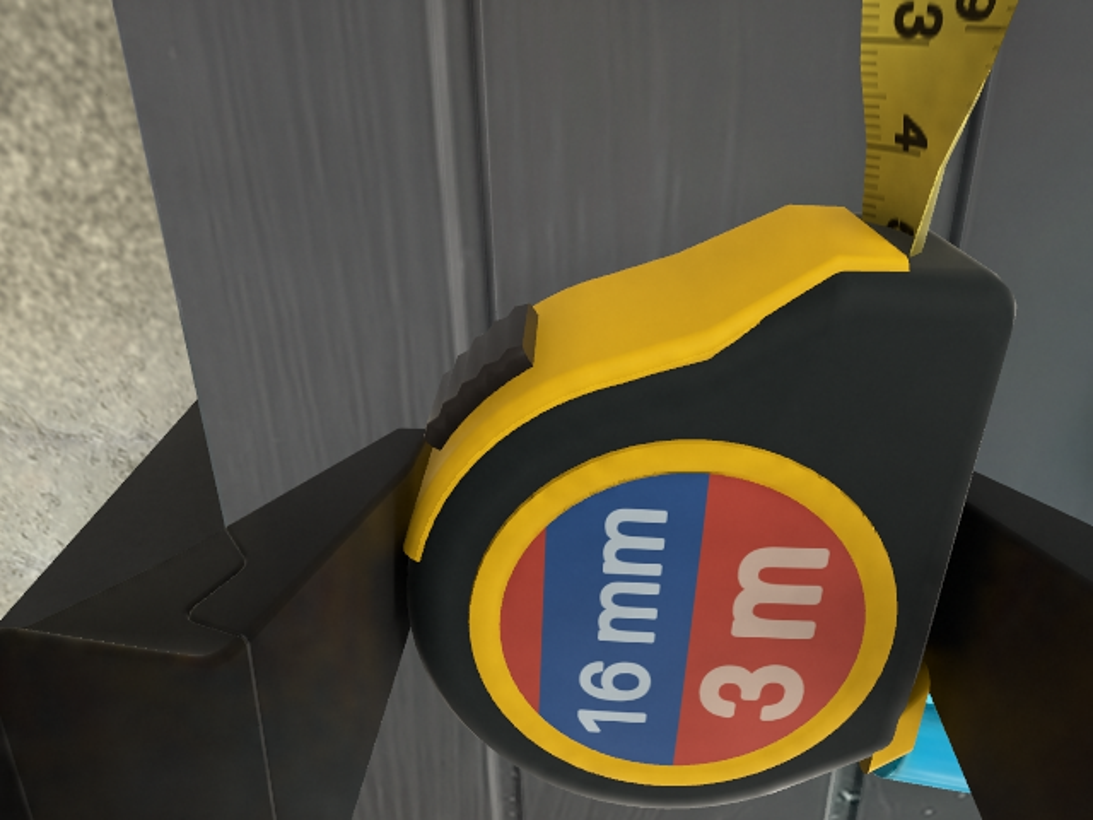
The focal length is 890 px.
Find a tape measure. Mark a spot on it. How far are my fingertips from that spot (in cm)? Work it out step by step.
Where the fingertips would meet: at (637, 476), depth ~ 11.1 cm
Tape measure: at (697, 421), depth ~ 7.9 cm
Ahead = object depth - fingertip depth = 7.9 - 11.1 = -3.2 cm
Right of the fingertips ~ 0.2 cm
Down from the fingertips ~ -0.7 cm
Total distance = sqrt(ahead**2 + right**2 + down**2) = sqrt((-3.2)**2 + 0.2**2 + (-0.7)**2) = 3.3 cm
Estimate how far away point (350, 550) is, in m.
0.078
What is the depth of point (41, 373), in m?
0.986
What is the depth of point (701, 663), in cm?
9.0
